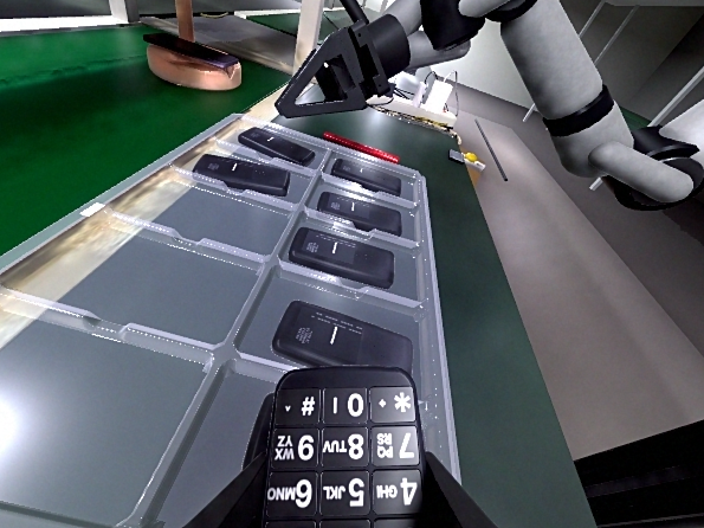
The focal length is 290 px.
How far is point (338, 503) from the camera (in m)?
0.078
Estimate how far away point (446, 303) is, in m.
0.301
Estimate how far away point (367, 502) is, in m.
0.078
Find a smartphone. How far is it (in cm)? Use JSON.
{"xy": [198, 52], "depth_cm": 52.1}
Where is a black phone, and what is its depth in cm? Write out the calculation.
Location: (361, 264)
Endpoints: (291, 242), (395, 272)
Span in pixels = √((395 − 291)² + (272 − 242)²) = 108 px
Real span ≈ 10.8 cm
Depth = focal length × real span ÷ span in pixels = 290 × 10.8 ÷ 108 = 29.0 cm
